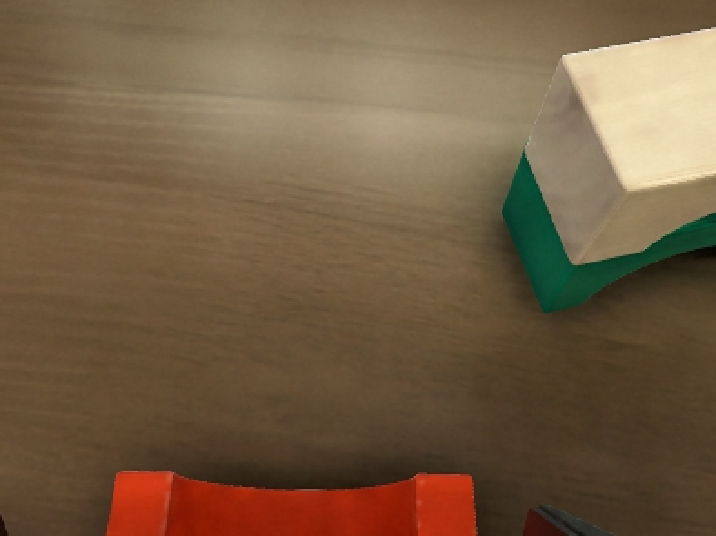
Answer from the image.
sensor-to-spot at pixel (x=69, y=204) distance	18 centimeters
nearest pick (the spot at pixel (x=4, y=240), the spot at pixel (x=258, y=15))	the spot at pixel (x=4, y=240)
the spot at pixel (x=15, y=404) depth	15 centimeters
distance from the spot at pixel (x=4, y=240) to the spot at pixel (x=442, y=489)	12 centimeters
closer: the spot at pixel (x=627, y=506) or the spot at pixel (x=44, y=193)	the spot at pixel (x=627, y=506)
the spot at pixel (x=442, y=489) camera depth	12 centimeters
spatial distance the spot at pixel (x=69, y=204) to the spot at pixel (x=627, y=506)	15 centimeters
